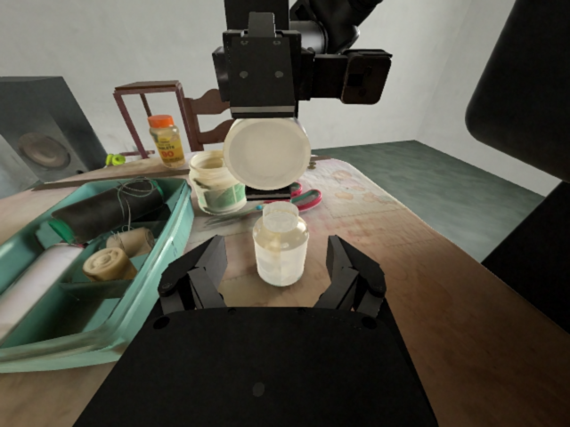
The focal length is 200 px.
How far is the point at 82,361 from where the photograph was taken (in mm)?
164

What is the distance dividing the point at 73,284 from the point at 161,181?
165 millimetres

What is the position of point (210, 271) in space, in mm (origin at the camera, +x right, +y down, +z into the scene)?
(-45, 35, 120)

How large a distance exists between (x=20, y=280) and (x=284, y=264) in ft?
0.841

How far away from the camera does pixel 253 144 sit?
0.105 meters

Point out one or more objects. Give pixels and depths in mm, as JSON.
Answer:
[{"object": "large black thread cone", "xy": [70, 218], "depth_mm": 215}, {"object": "translucent bottle", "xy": [289, 250], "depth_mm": 191}, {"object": "beige thread spool", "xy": [137, 243], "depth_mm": 247}, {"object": "tan thread spool", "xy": [111, 265], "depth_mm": 202}]

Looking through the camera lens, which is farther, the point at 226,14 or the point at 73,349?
the point at 226,14

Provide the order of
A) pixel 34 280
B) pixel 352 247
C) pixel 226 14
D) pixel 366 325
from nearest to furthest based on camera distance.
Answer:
pixel 366 325, pixel 352 247, pixel 34 280, pixel 226 14

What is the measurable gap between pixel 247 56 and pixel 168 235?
20.3 cm

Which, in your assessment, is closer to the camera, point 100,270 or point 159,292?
point 159,292

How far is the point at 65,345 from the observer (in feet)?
0.453

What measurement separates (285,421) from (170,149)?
1.684ft

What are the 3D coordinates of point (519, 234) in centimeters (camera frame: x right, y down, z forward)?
(37.2, 3.3, 31.5)

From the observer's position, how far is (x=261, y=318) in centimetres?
6.6

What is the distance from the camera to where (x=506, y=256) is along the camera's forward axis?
1.094ft

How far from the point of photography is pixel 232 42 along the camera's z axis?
89 mm

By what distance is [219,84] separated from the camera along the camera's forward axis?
7.89 inches

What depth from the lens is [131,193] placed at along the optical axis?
259 millimetres
